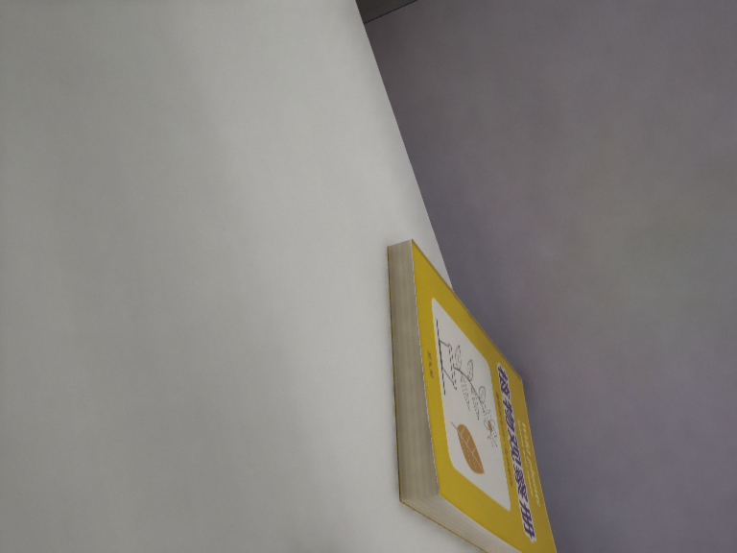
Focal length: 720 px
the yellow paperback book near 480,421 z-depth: 16.6 inches.
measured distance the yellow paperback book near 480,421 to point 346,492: 6.1 inches.
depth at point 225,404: 9.0 inches.
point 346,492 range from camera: 11.3 inches.
